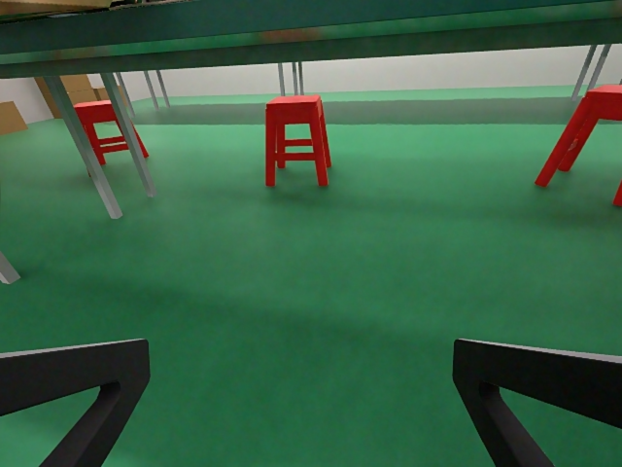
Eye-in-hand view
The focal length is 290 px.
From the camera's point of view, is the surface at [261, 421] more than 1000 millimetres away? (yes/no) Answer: No
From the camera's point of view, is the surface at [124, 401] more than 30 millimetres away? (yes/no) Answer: Yes
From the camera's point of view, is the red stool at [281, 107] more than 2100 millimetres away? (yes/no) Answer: No
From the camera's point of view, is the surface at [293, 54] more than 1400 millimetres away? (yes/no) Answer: No
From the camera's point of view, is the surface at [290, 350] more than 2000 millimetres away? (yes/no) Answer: No
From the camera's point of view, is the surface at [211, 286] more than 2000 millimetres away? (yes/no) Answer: No
